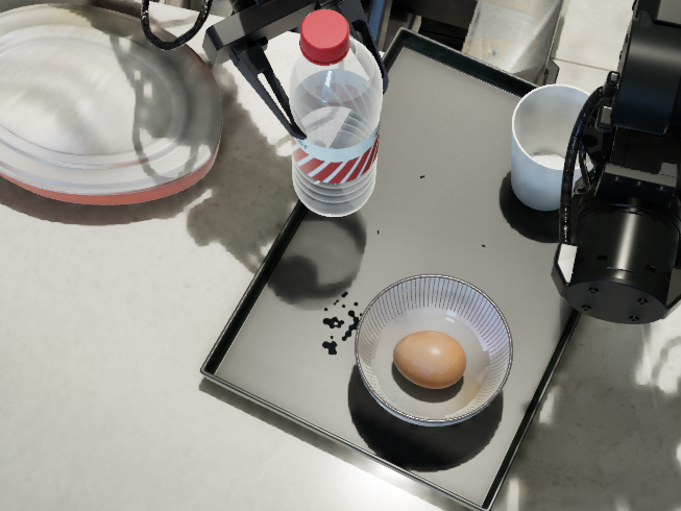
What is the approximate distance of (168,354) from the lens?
3.538 feet

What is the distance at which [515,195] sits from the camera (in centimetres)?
113.5

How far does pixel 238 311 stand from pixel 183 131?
6.01 inches

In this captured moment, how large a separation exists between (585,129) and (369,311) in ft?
0.977

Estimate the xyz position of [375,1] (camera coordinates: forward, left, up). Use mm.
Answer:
(1792, -46, 331)

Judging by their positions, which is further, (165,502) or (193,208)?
(193,208)

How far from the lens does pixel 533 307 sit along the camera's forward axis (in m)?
1.094

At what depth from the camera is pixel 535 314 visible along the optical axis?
109.1cm

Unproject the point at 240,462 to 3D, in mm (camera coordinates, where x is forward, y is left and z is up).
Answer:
(1043, 76, -156)

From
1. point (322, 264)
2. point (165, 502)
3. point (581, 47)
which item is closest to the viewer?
point (165, 502)

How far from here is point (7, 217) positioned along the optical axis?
3.694ft

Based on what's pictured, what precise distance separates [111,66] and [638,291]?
55.3 cm

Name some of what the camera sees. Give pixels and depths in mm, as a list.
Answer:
- clear water bottle (342, 131): 927 mm
- brown egg (427, 351): 1016 mm
- oval kitchenware (65, 84): 1119 mm

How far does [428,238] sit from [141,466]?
29.1 cm

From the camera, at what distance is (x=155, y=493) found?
103.3 centimetres

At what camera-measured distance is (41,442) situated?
104.8cm

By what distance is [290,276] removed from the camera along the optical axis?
1102 mm

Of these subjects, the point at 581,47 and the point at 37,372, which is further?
the point at 581,47
